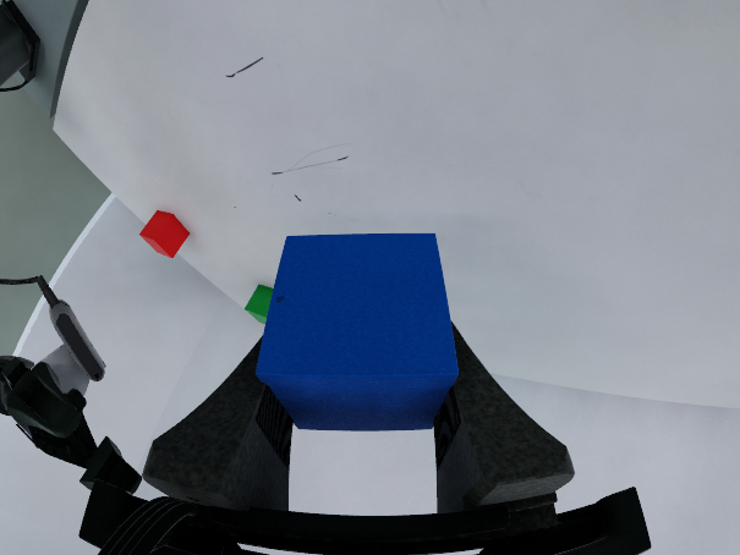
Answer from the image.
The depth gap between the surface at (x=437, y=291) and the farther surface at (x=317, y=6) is 3.3 cm.
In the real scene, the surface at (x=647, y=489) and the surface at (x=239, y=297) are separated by 79.3 cm, point to point.
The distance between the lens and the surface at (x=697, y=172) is 10.5 cm.
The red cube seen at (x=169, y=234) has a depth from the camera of 43.9 cm.
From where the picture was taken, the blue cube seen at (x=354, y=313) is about 8.8 cm away.
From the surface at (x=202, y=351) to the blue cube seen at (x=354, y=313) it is 82.7 cm.
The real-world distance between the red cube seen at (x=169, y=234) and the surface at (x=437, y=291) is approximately 47.4 cm.
